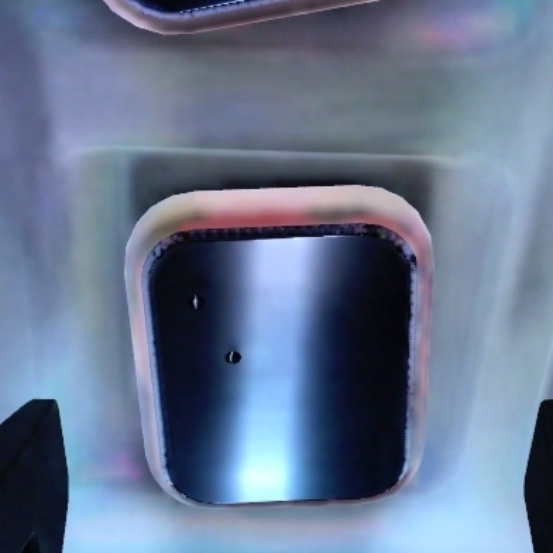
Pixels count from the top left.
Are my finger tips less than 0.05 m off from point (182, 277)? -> Yes
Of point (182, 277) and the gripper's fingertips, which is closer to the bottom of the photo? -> The gripper's fingertips
